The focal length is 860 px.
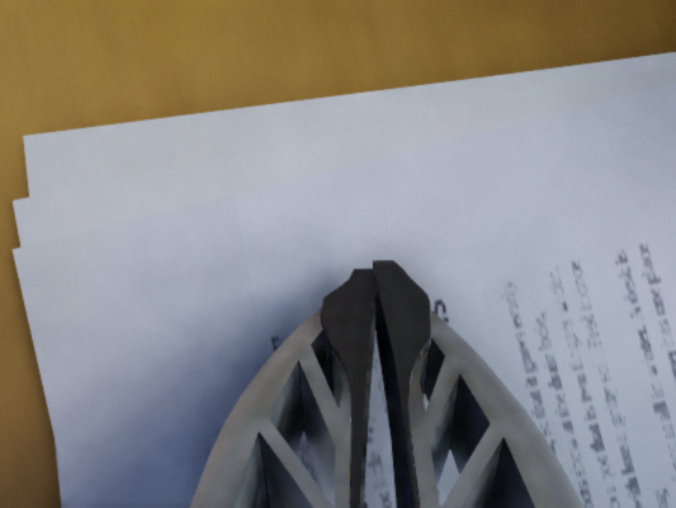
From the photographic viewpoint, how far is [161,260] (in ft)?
0.54

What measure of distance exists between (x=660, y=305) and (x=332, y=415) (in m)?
0.08

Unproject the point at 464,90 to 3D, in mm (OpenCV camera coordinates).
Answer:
(24, -31, 166)

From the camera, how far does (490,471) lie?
0.368 feet

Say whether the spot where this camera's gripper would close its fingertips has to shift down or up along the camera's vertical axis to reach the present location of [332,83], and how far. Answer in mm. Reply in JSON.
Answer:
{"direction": "up", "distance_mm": 42}

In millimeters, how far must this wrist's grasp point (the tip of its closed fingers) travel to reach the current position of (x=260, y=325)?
26

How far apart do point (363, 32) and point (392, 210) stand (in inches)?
1.40

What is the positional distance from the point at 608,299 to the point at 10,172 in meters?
0.12

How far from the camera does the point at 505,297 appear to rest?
163mm

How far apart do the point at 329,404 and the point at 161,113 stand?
7.8 centimetres

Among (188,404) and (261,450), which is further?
(188,404)

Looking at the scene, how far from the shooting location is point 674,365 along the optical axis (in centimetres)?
16.1

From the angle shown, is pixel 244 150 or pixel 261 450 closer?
pixel 261 450

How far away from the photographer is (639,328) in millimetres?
162

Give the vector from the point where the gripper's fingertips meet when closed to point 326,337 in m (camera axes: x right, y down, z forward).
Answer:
(-0.008, 0.004, -0.019)

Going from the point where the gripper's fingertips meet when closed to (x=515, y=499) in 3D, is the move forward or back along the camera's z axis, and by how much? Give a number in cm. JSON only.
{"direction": "back", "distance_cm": 3.9}

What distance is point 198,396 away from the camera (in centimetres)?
16.4

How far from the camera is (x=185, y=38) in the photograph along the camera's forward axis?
16.9 cm

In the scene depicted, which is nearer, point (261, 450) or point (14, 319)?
point (261, 450)

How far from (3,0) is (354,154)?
0.08 m

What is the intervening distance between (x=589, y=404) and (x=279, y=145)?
0.08m

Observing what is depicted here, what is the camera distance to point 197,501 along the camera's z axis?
0.345 ft

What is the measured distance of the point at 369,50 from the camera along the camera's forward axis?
0.17m

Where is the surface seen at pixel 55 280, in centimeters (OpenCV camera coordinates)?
(-5.4, 0.5, 16.5)

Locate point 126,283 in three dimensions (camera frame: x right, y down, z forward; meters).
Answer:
(-0.040, 0.006, 0.165)
